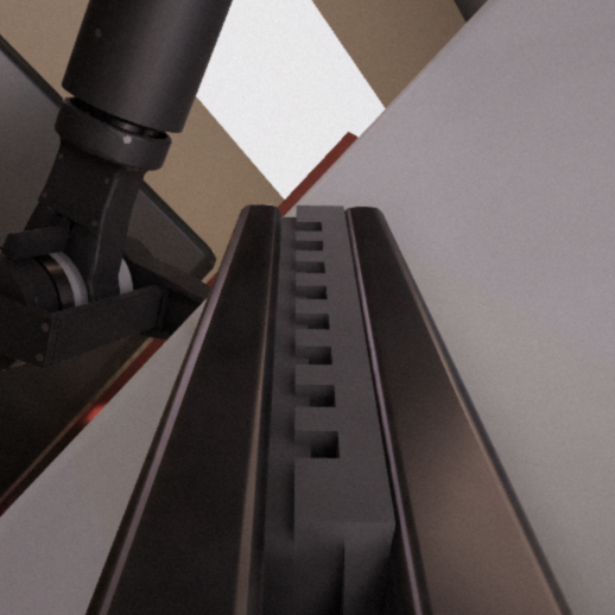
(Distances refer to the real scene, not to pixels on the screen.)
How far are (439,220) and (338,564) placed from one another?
0.197 ft

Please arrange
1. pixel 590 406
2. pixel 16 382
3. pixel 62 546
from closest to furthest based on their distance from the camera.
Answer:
pixel 590 406
pixel 62 546
pixel 16 382

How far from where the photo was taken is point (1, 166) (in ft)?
4.290

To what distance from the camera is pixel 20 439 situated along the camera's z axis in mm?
1509

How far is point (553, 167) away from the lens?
0.082 metres

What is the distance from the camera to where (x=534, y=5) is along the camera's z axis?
0.332 ft

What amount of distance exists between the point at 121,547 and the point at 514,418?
0.147 feet

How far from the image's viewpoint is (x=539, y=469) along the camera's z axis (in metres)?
0.064

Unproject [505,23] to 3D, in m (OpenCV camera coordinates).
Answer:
(0.026, -0.038, 0.103)

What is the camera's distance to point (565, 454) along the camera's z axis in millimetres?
63

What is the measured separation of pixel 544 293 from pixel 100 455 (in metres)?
0.057

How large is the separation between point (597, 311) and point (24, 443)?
1.578m

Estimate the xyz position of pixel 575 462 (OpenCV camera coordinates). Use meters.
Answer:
(0.021, 0.012, 0.062)

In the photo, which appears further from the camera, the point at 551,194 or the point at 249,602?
the point at 551,194

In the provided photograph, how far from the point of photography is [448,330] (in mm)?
77

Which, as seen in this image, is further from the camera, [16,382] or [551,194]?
[16,382]

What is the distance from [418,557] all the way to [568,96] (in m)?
0.071

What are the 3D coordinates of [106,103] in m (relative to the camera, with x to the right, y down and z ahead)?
(-0.120, -0.121, 0.454)

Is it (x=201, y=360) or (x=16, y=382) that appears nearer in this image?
(x=201, y=360)

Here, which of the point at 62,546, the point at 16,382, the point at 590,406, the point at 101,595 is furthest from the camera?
the point at 16,382

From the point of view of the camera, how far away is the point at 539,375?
69mm

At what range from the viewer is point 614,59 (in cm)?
8.6
